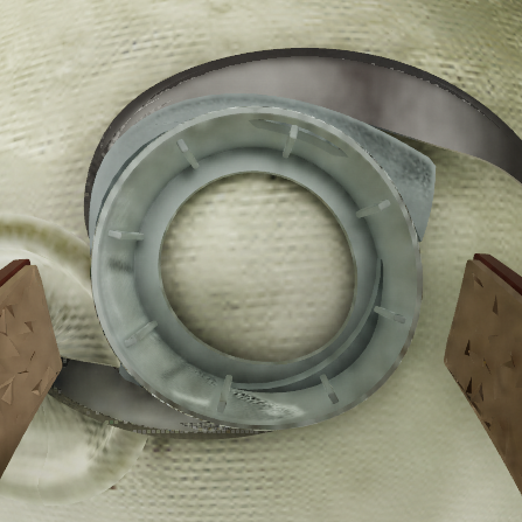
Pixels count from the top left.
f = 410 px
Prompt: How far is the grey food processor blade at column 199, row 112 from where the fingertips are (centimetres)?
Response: Around 3.9 centimeters, I'd say.

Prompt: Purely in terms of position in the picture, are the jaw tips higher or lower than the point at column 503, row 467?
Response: The jaw tips are higher in the picture.

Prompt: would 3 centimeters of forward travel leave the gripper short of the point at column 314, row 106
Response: No

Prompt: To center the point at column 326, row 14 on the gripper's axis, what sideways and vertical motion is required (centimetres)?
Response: Approximately 2.0 centimeters right and 6.3 centimeters up.

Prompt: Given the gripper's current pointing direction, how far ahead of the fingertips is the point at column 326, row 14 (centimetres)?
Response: 5.4 centimeters or so.

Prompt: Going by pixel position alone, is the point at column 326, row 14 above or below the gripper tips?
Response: The point at column 326, row 14 appears above the gripper tips in the image.

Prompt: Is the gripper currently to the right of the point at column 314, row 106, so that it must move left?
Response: No

